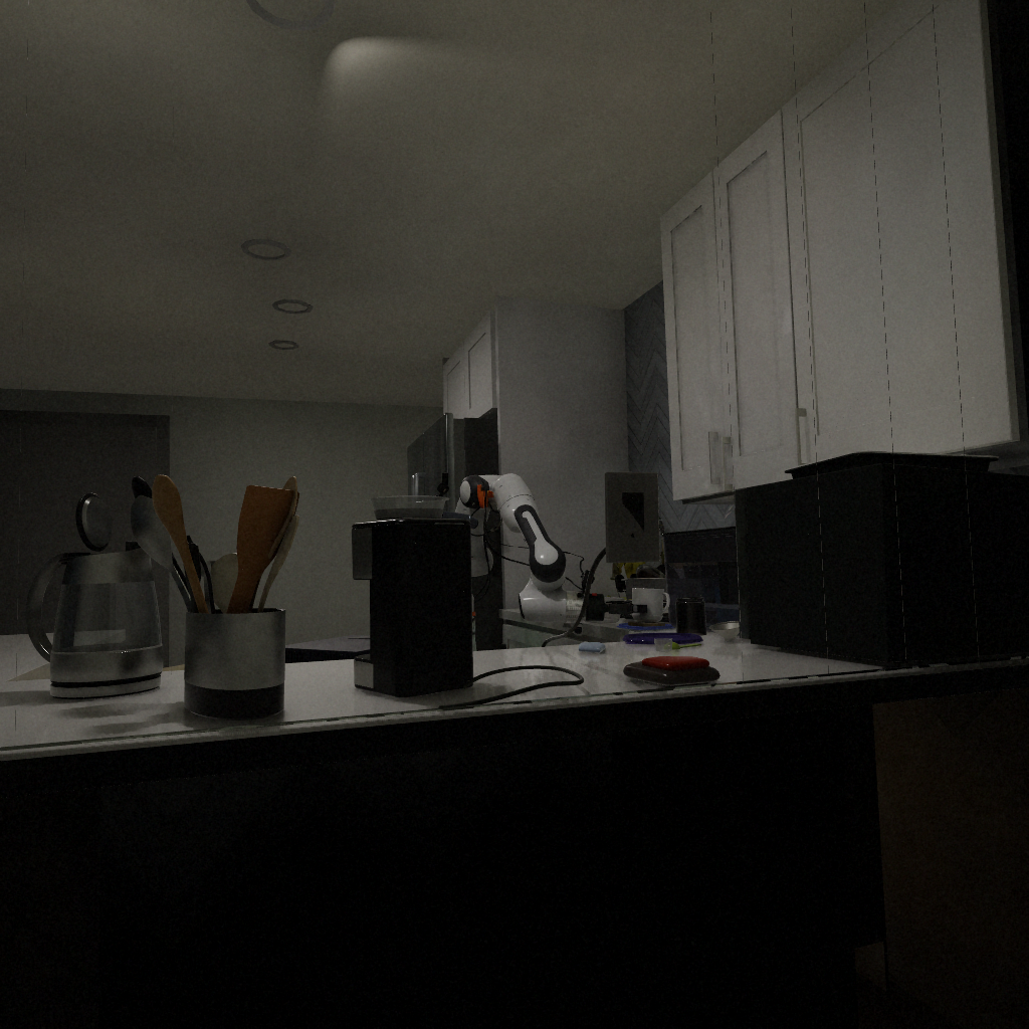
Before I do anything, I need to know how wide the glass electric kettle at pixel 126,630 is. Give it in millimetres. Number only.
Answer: 223
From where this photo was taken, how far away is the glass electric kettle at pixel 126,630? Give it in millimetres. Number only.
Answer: 1124
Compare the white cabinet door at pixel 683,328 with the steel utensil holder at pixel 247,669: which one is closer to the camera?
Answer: steel utensil holder
